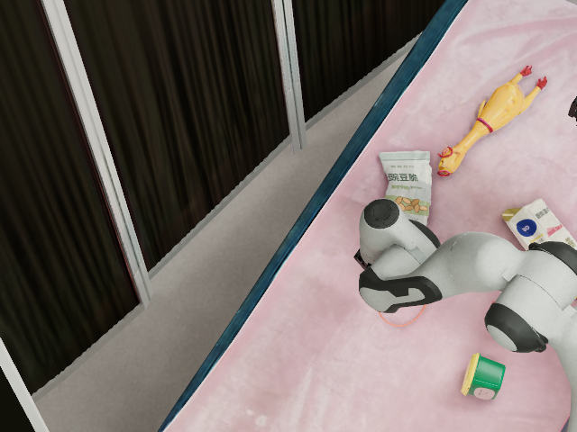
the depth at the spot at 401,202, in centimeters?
432 cm
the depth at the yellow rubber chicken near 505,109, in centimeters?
437 cm
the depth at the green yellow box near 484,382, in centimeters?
407 cm
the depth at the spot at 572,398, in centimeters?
370 cm
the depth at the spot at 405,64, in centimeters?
450 cm
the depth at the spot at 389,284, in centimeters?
380 cm
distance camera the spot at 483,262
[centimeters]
357 cm
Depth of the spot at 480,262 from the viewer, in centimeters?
357 cm
